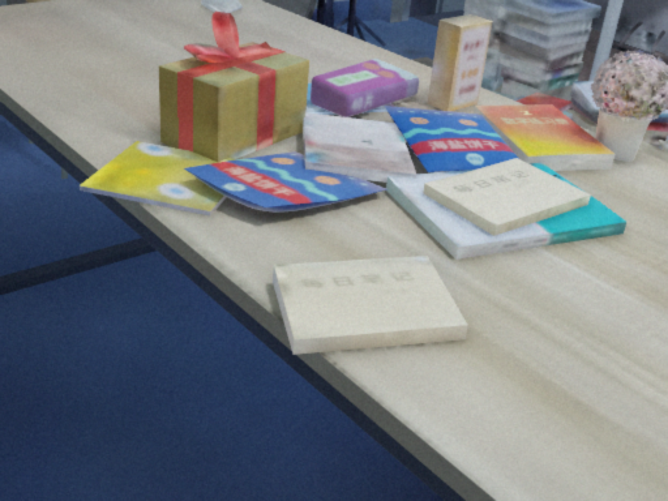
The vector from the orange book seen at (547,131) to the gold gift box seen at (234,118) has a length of 53.7 centimetres.
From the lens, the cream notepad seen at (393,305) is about 87.6 centimetres away.
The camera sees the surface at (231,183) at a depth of 108.9 centimetres.
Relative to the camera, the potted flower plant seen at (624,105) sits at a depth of 128.1 centimetres.
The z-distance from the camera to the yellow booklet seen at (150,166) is 115.8 centimetres.
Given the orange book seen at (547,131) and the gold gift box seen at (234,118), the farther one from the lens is the orange book.
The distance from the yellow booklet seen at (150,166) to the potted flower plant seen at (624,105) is 74.4 centimetres.
